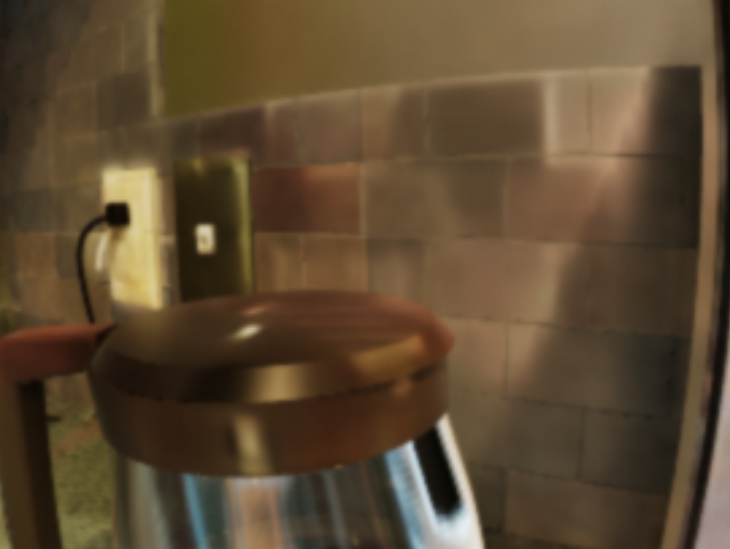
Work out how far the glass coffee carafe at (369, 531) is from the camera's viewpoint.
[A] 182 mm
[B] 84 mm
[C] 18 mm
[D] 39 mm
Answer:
[A]
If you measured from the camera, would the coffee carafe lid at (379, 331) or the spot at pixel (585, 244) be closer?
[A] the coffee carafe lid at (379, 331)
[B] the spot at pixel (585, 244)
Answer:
[A]
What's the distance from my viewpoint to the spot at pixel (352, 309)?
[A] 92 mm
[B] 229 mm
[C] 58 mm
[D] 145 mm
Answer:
[B]
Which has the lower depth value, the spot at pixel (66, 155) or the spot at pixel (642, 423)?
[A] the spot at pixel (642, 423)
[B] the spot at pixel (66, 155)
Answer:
[A]
